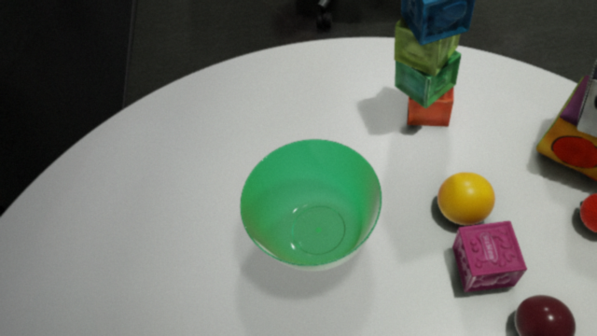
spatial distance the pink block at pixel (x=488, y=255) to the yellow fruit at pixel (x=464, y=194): 71 millimetres.
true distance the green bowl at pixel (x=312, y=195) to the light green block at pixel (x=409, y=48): 208 millimetres.
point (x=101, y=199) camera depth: 660 millimetres.
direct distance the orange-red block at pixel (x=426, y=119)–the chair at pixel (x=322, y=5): 1224 millimetres.
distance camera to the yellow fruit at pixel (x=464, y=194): 529 millimetres.
